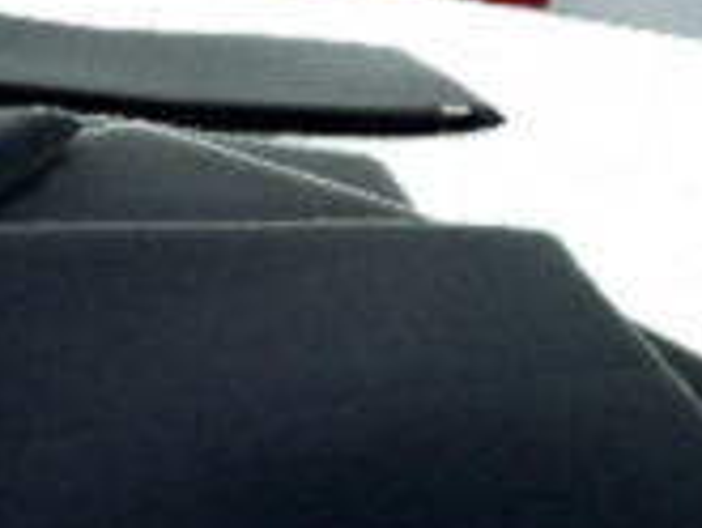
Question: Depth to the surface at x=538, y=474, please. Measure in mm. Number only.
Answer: 93

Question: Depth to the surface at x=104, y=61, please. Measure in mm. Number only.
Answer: 334

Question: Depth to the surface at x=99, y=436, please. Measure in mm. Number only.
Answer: 98

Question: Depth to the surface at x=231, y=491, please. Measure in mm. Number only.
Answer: 92

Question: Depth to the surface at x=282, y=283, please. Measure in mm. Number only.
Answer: 129

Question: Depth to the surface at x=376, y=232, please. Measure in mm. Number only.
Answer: 145

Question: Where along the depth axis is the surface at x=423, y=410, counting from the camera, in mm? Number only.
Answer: 103

